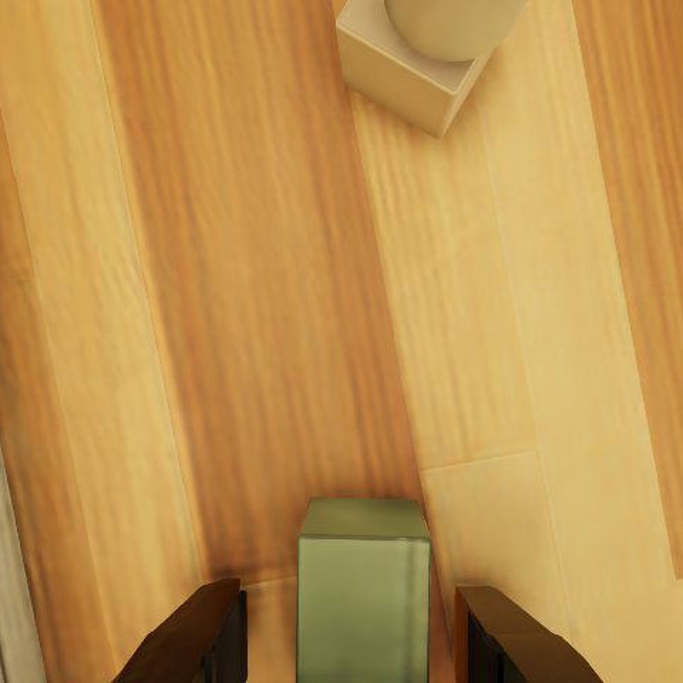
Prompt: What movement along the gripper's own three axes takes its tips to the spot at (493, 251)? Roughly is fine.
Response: Right 0.04 m, up 0.09 m and forward 0.01 m.

